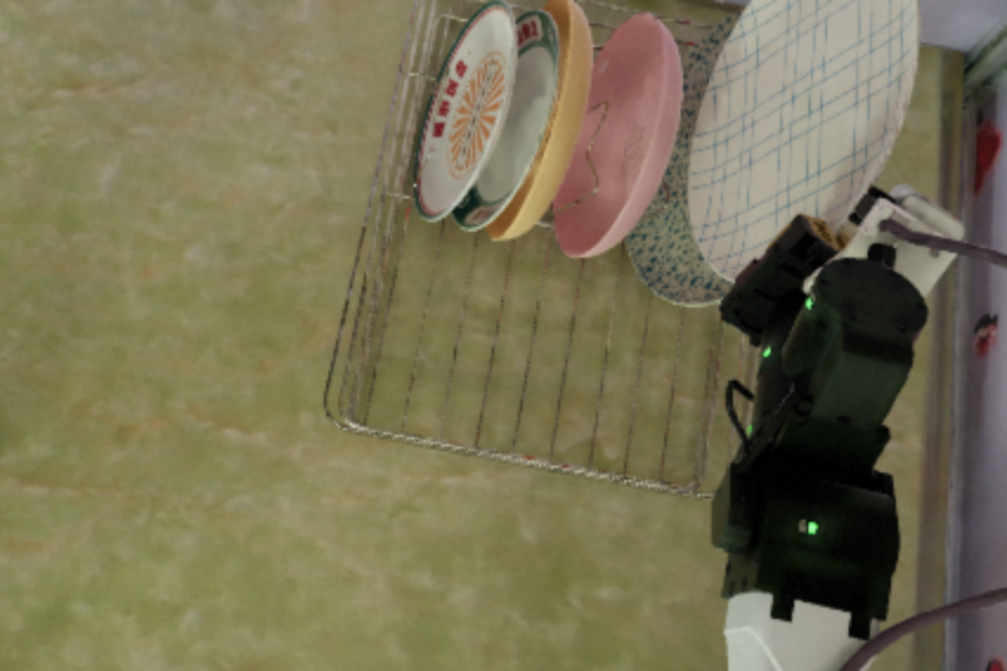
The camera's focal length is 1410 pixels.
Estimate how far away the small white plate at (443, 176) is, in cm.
108.9
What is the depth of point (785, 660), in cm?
64.5
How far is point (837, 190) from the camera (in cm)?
88.8
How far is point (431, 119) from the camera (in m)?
1.18
